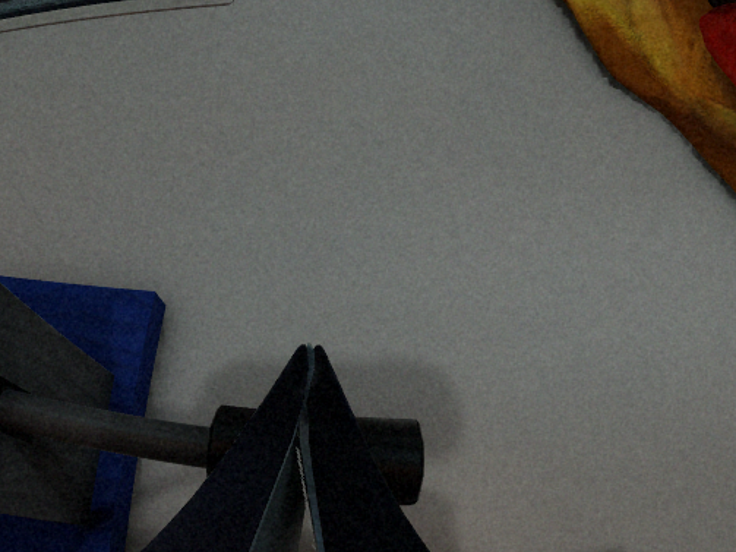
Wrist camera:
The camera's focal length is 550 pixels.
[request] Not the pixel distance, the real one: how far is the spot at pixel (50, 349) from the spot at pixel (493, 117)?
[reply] 19.4 centimetres
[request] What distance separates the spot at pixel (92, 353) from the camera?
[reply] 16.5 centimetres
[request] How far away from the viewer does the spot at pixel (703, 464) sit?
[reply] 16.1 centimetres
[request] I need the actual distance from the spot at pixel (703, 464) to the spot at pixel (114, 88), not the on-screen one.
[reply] 30.0 centimetres
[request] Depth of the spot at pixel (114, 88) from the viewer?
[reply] 24.0 centimetres
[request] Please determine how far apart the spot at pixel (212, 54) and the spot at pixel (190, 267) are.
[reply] 11.9 centimetres
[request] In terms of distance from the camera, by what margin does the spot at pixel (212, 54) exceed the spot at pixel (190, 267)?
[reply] 5.3 centimetres
